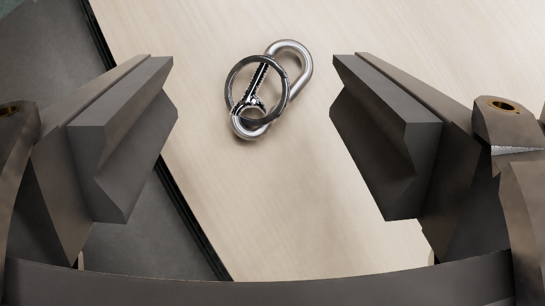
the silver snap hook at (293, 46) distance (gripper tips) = 4 cm.
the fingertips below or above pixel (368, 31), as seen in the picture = Below.
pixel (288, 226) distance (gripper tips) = 7 cm.
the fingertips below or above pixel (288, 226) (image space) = Above.
